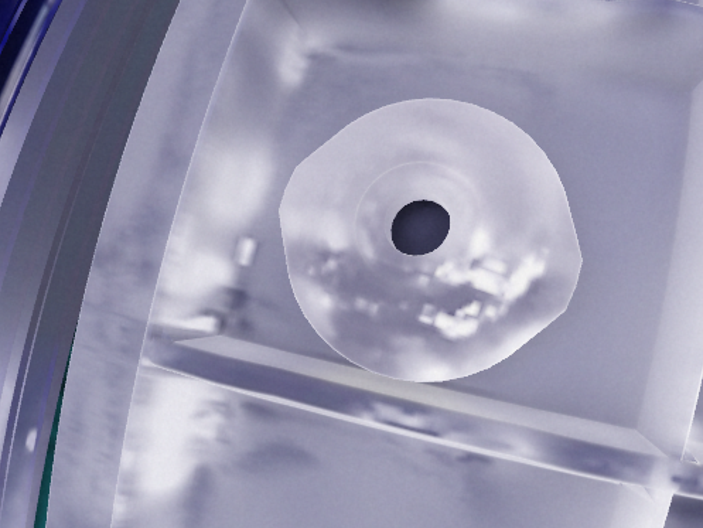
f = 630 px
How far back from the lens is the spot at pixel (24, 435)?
About 243 mm
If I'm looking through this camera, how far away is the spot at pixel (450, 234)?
About 79 mm
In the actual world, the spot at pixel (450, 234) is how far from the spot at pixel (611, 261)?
About 24 mm
